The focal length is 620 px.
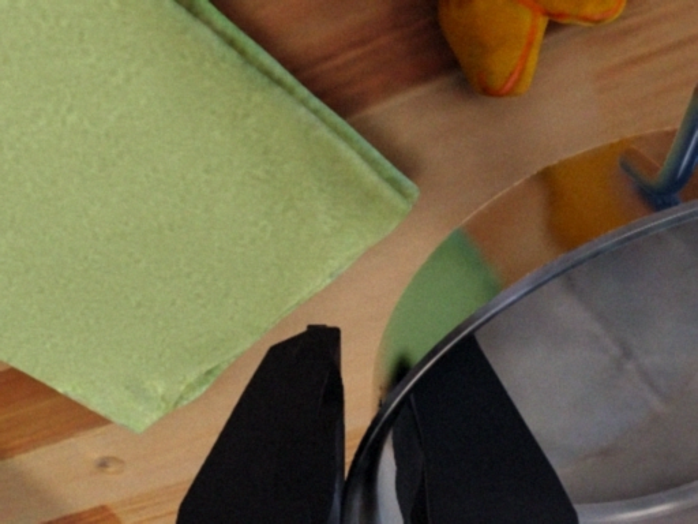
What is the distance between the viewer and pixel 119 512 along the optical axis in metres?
0.207

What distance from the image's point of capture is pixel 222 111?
125mm

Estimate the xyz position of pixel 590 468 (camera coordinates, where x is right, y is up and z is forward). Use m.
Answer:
(0.049, -0.042, 0.124)

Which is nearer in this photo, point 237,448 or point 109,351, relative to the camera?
point 237,448

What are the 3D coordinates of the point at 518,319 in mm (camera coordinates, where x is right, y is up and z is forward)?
(28, -10, 103)

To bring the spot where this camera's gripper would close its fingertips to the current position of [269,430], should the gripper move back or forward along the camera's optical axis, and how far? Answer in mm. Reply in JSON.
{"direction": "back", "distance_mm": 26}

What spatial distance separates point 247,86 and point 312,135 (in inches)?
0.62

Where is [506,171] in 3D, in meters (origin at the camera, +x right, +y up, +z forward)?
(0.036, 0.021, 0.139)

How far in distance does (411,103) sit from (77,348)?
10.3cm

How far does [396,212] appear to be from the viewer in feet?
0.433

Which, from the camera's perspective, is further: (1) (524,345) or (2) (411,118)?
(2) (411,118)

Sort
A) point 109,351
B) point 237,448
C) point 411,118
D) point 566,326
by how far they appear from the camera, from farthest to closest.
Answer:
point 109,351, point 411,118, point 566,326, point 237,448

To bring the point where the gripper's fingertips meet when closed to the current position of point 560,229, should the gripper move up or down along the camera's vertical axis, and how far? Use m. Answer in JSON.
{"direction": "up", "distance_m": 0.025}

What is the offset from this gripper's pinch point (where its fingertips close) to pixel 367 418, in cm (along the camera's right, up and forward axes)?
(0.2, -2.5, 8.1)

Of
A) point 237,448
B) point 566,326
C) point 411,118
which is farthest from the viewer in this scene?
point 411,118

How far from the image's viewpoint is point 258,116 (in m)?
0.124

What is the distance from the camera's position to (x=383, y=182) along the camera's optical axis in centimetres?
12.9

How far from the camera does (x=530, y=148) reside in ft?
0.447

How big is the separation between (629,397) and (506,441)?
0.050 meters

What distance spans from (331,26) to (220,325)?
76 mm

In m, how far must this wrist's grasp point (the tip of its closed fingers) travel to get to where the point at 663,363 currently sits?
0.053

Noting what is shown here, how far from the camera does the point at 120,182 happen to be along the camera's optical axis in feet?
0.436

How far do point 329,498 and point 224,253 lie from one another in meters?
0.085

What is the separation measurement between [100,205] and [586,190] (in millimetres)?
104

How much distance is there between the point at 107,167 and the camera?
0.131 m

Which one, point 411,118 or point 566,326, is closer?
point 566,326

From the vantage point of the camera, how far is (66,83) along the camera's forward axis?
0.121 meters
